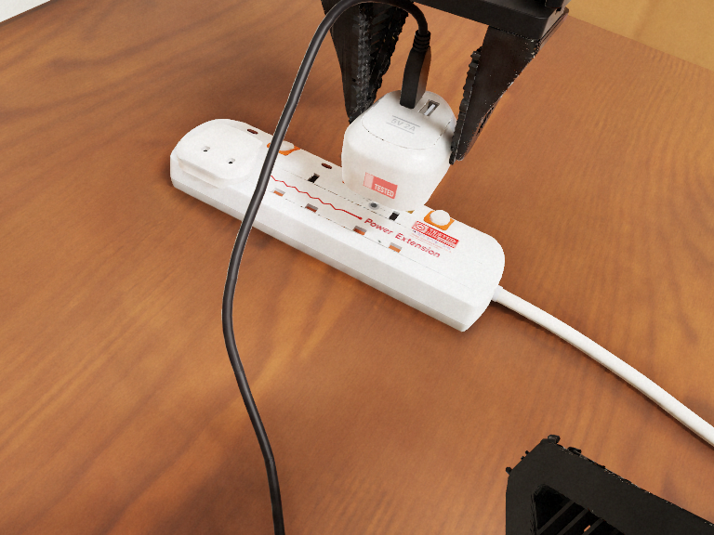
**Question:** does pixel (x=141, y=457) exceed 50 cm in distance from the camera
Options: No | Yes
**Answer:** No

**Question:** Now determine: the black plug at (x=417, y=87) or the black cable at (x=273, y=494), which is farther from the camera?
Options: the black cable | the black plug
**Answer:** the black plug

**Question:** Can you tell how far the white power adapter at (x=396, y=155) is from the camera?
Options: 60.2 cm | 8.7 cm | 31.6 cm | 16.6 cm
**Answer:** 31.6 cm

